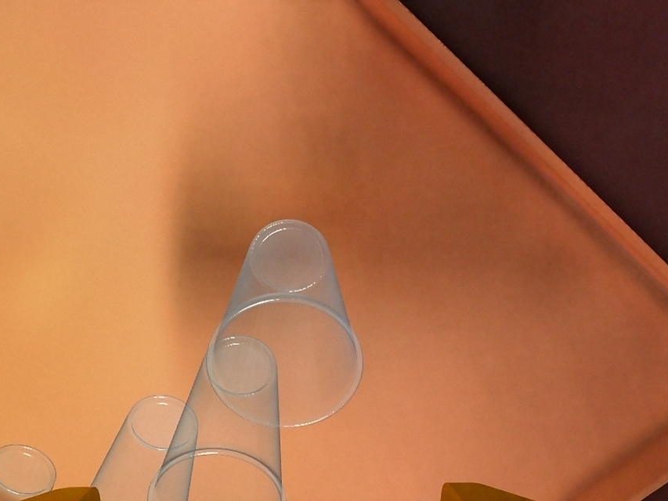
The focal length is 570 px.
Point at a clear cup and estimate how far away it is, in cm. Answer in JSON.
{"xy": [276, 367], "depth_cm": 14.0}
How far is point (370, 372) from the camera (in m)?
0.183
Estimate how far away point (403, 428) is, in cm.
19.2
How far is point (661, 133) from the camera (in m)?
0.155
